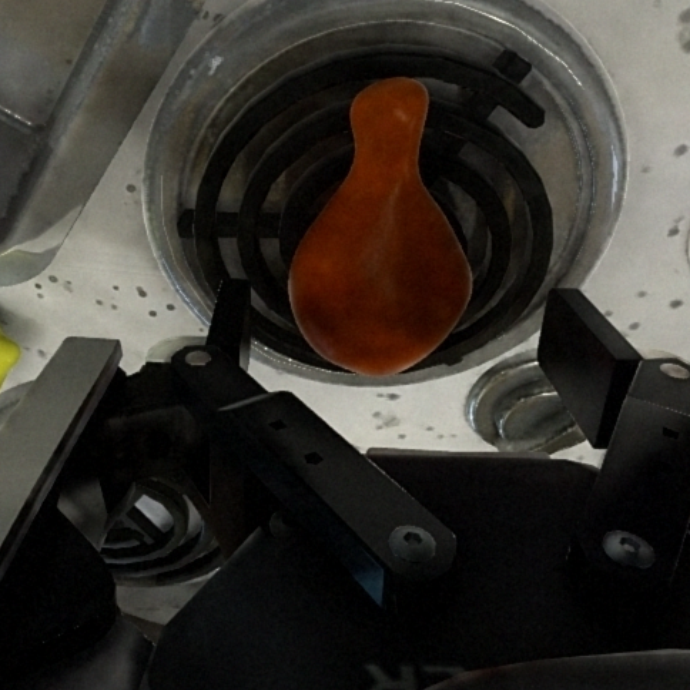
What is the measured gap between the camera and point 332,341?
6.47 inches

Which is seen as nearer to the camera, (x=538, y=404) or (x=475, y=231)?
(x=475, y=231)

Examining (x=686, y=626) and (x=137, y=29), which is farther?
(x=137, y=29)

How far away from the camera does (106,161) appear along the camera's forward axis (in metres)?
0.17

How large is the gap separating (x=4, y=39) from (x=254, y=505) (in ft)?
0.66

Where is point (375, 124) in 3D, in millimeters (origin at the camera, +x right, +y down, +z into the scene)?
(6, -48, 138)

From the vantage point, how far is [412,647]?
0.07 m

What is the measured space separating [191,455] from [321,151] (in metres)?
0.09

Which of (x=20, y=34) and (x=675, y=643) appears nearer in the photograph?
(x=675, y=643)

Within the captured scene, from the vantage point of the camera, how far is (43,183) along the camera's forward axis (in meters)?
0.18

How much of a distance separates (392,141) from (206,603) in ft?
0.33

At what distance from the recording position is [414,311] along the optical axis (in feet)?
0.52

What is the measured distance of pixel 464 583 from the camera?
82 mm

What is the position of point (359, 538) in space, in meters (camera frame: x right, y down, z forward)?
(0.001, 0.022, 0.078)

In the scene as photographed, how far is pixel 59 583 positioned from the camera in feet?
0.26

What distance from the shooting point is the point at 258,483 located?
103 millimetres

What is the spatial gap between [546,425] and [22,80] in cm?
22.5
